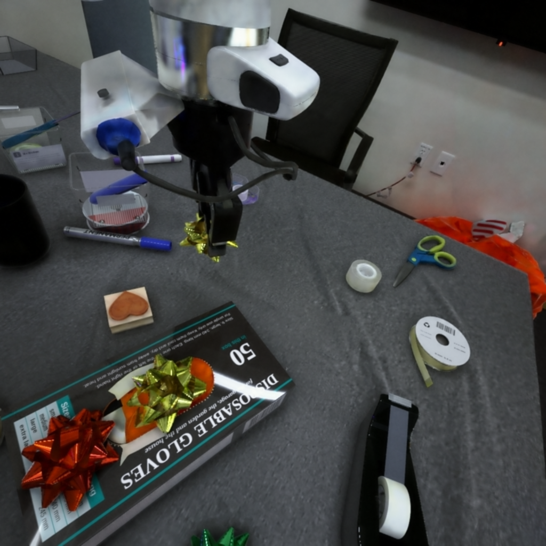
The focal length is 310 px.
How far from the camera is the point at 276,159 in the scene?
2.557ft

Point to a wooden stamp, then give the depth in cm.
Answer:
[136,302], 40.0 cm

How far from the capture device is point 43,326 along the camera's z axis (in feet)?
1.252

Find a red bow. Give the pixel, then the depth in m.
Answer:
[85,451], 0.239 m

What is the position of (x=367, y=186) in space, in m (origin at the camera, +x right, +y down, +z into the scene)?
(0.598, -0.551, 1.941)

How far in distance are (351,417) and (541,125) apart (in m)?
1.715

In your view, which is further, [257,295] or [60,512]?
[257,295]

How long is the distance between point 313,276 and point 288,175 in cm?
20.5

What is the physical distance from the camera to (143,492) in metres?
0.247

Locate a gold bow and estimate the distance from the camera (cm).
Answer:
(199,243), 36.8 cm

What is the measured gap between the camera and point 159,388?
11.44 inches

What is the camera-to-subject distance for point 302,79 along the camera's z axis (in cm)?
22.8

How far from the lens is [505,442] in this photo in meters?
0.387

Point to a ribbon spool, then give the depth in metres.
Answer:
[430,346], 0.440 metres

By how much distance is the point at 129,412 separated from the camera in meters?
0.283

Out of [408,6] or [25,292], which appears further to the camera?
[408,6]

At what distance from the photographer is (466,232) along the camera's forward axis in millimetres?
1518

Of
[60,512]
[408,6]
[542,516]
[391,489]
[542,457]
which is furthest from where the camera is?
[408,6]

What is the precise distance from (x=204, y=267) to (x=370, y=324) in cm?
27.7

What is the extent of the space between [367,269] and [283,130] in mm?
1118

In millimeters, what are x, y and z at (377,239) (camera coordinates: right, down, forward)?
(215, -68, 626)
